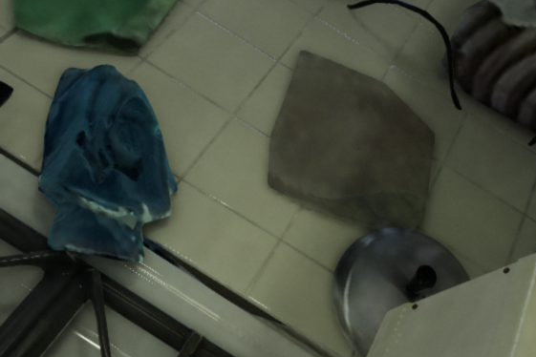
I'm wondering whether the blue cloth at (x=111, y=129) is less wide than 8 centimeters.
no
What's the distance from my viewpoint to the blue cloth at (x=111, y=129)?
69.2 centimeters
